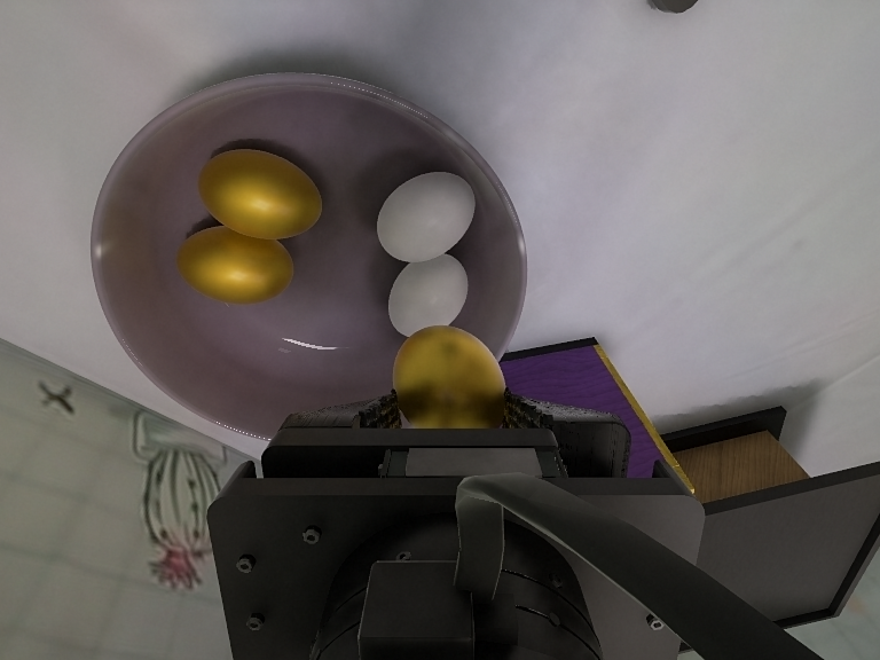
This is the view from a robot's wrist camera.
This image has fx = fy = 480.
To line the gripper up with the white egg at <433, 219>, it needs to move one centimetre left.
The gold egg at <281, 189> sits fourteen centimetres from the gripper's fingertips.
In my own camera frame, to point at the white egg at <433, 219> I have to go up.
The approach-axis offset between the TCP and the white egg at <433, 219> is seven centimetres.
